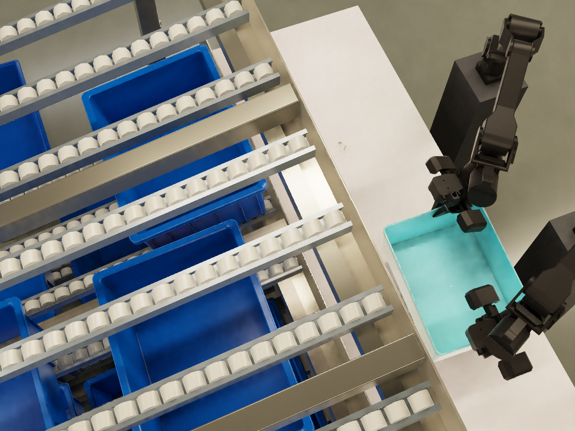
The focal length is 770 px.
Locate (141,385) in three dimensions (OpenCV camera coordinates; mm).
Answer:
(-285, 332, 1502)

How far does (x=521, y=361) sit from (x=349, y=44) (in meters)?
0.995

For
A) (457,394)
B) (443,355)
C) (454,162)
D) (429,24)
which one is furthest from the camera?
(429,24)

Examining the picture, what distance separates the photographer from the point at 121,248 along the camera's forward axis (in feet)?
7.375

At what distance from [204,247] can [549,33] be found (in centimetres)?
196.3

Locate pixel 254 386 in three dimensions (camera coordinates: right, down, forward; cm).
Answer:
(-6.7, 34.3, 153.9)

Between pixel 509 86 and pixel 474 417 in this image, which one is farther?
pixel 474 417

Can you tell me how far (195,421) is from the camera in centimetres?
152.7

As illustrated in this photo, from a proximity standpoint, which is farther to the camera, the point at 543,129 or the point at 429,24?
the point at 429,24

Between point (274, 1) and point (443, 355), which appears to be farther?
point (274, 1)

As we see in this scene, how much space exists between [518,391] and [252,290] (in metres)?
0.622

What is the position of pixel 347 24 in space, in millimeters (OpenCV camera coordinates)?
(166, -523, 2112)

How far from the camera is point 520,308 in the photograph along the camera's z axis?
1387 mm

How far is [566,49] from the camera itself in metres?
2.910

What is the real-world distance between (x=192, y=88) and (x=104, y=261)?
0.694 meters

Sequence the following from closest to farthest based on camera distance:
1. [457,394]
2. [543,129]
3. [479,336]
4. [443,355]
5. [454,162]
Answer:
[479,336], [443,355], [457,394], [454,162], [543,129]

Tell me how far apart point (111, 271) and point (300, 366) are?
0.599 metres

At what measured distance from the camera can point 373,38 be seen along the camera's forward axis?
2093 mm

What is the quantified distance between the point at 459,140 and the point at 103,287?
3.604 ft

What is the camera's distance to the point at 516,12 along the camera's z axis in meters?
2.983

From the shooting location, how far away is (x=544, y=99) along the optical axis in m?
2.809

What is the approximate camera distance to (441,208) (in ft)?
5.512

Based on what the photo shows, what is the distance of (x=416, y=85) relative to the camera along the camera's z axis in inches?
111.14
